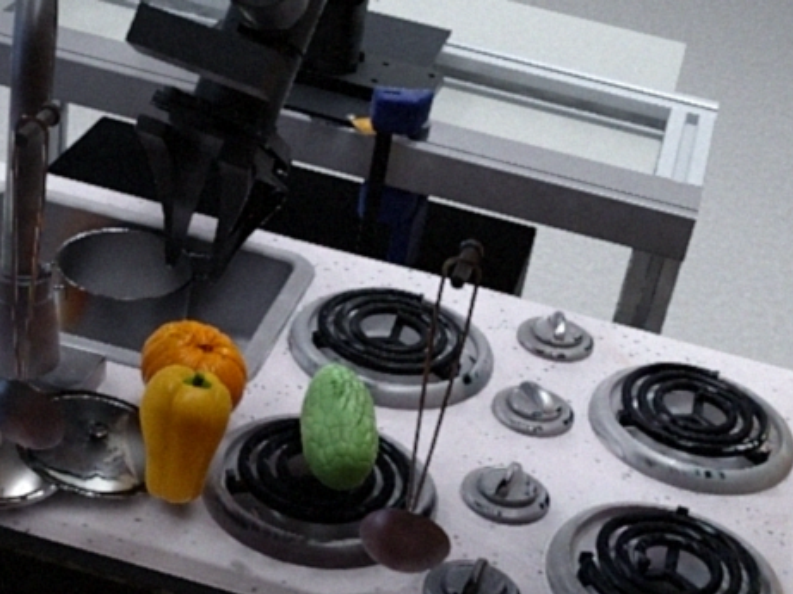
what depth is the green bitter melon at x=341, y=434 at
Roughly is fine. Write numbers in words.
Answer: Eighty-four centimetres
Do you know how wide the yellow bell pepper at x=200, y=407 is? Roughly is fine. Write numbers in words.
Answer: Four centimetres
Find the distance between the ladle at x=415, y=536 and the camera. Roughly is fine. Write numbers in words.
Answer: Seventy-six centimetres
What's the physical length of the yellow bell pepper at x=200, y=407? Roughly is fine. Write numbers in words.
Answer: Seven centimetres
